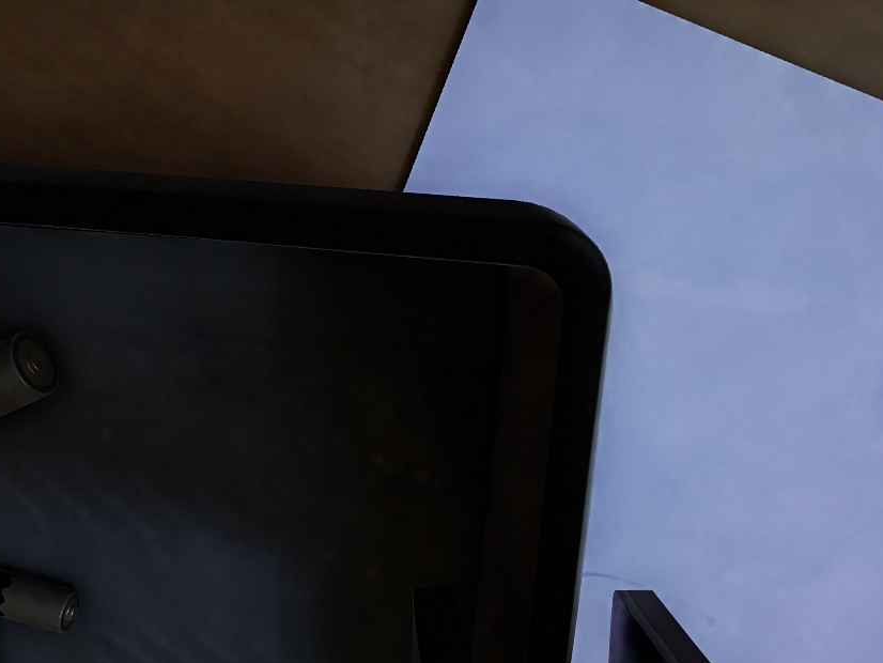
(1) Based on the wrist camera, what up or down move of the end effector aligns it with the spot at pixel (866, 197)? A rough figure will do. Write numbers in words.
Solution: three inches up
(2) Before grasping, in my camera's picture, do I need to go up or down to point straight at the spot at pixel (659, 510)?
Solution: up
(3) What is the forward (approach-axis) distance from the jaw tips to the spot at pixel (659, 510)? A rough figure will do. Write numbers in words.
Solution: one inch
(4) Is the spot at pixel (659, 510) leftward or rightward of the gripper?
Solution: right
(5) Should you shift left or right to be lined up with the spot at pixel (762, 571)?
Solution: right
(6) Compared with the jaws, is the spot at pixel (866, 197) on the left or the right?
Solution: right
(7) How far must you still advance to be level with the spot at pixel (762, 571)? A rough figure will do. Write numbers in words.
Solution: one inch
